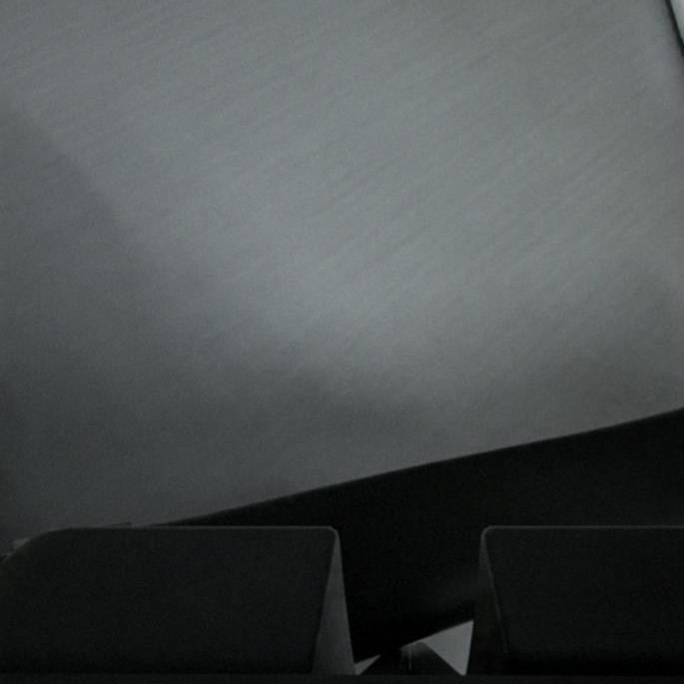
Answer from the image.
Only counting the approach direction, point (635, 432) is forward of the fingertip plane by 13 mm.
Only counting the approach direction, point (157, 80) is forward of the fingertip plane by 168 mm.
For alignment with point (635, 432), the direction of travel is right.
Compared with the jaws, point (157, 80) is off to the left.
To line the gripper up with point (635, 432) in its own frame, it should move 38 mm right and 41 mm up.
